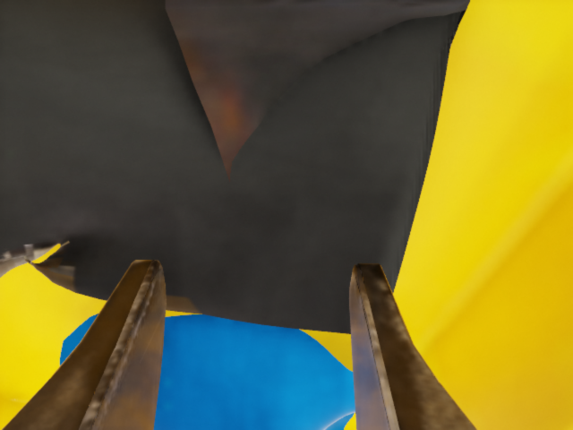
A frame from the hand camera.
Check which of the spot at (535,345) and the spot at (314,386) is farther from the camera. The spot at (314,386).
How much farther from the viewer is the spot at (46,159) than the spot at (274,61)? 0.026m.
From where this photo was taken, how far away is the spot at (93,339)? 0.088m.
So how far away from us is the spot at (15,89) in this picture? 0.116m.
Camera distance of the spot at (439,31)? 0.108m.
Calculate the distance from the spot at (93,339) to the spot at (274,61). 0.061m.
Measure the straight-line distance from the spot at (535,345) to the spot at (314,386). 0.088m.
